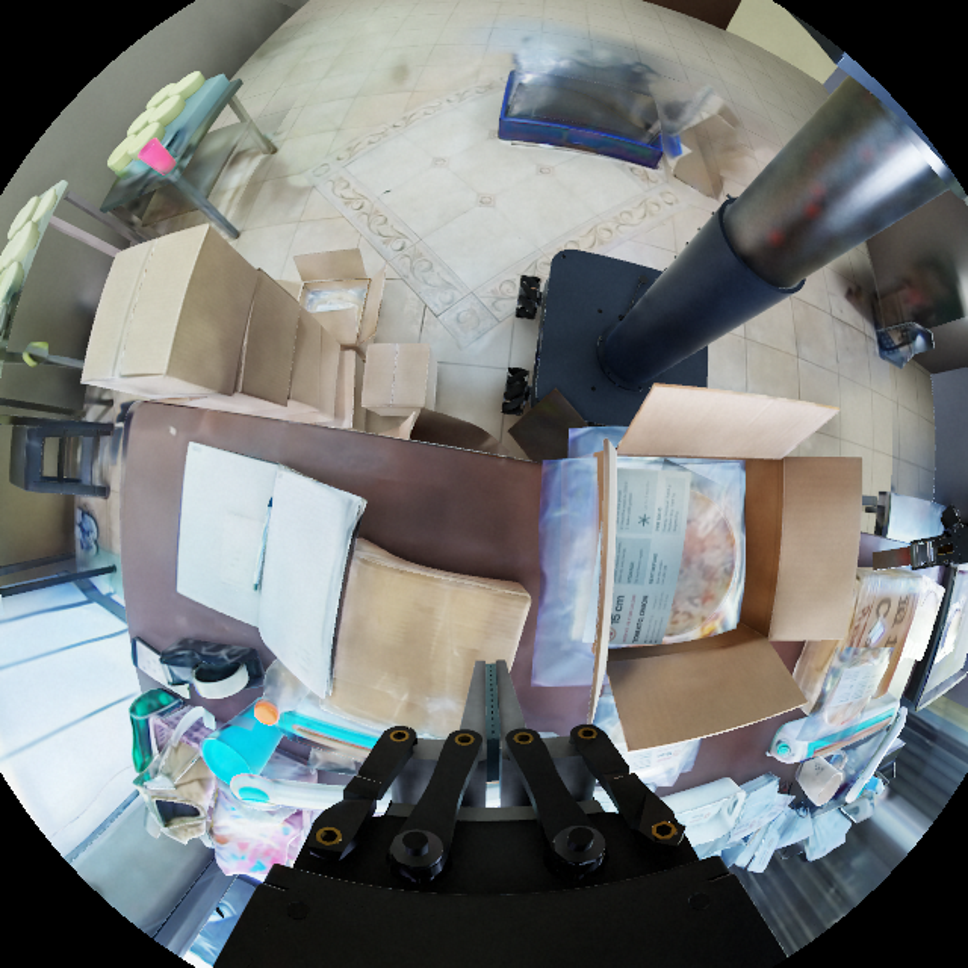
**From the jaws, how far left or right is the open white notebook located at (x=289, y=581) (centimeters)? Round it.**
For the open white notebook located at (x=289, y=581): 23 cm to the left.

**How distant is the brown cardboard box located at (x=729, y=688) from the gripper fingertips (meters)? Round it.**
Around 0.21 m, I'd say.

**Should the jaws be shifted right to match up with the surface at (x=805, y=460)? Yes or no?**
Yes

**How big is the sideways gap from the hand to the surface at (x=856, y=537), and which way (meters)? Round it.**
Maybe 0.33 m to the right.

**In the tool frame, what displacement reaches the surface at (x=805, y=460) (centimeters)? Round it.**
The hand-frame displacement from the fingertips to the surface at (x=805, y=460) is 28 cm to the right, 11 cm up and 9 cm forward.

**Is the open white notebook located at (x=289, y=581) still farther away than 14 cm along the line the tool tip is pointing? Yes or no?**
Yes

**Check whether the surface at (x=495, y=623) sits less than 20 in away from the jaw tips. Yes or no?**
Yes

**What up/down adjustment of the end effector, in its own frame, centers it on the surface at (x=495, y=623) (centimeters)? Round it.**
For the arm to point straight at the surface at (x=495, y=623), its up/down shift in gripper coordinates is 6 cm down.

